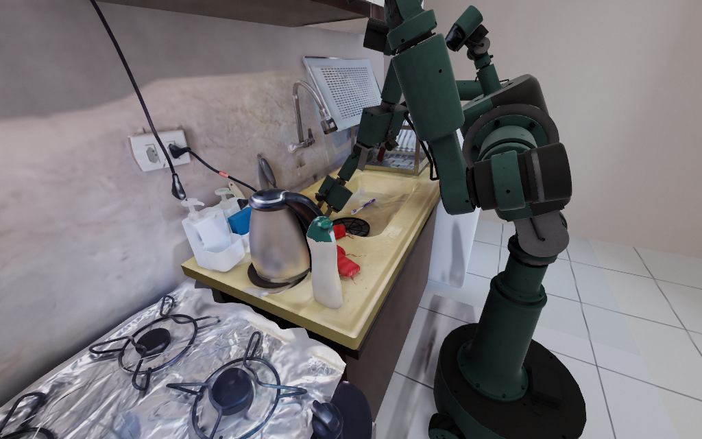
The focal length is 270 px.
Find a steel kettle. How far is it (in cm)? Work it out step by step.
Position in the image: (284, 260)
Edges: (276, 187), (298, 278)
Apparent size = sqrt((298 - 276)^2 + (278 - 187)^2) = 94 px
True size ≈ 21.7 cm
Depth = focal length * true size / apparent size = 270 * 21.7 / 94 = 62.3 cm
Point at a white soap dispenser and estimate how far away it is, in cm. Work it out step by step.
Position in the image: (213, 250)
Edges: (200, 201), (227, 270)
Apparent size = sqrt((227 - 200)^2 + (270 - 201)^2) = 74 px
True size ≈ 18.4 cm
Depth = focal length * true size / apparent size = 270 * 18.4 / 74 = 67.1 cm
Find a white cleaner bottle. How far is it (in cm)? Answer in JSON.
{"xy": [321, 245], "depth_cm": 50.8}
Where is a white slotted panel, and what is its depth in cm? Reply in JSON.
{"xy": [325, 96], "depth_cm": 108.6}
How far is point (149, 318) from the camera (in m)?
0.632
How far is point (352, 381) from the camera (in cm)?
75.3
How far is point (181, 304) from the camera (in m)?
0.667
